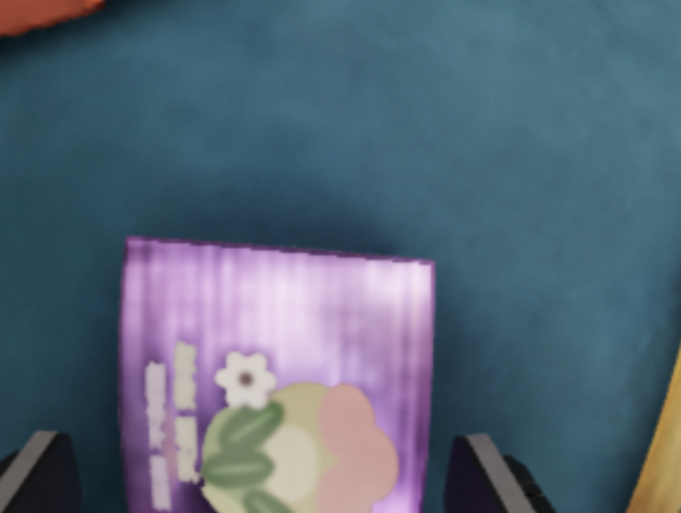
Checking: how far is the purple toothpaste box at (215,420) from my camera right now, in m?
0.093 m
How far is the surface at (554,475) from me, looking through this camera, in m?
0.139 m
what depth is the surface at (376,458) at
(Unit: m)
0.095 m
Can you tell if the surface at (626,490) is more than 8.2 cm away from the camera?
yes
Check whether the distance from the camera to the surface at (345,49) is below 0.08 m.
no
